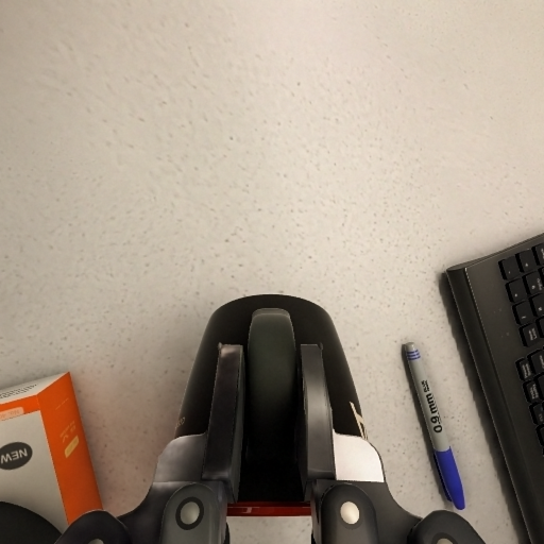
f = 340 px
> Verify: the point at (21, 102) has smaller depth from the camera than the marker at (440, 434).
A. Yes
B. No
A
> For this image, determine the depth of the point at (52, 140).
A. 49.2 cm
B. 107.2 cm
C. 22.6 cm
C
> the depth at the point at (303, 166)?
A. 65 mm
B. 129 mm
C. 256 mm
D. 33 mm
C
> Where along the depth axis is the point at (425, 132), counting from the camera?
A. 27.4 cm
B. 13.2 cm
A
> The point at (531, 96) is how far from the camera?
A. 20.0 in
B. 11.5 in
B
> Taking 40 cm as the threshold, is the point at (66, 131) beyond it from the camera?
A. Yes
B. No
B
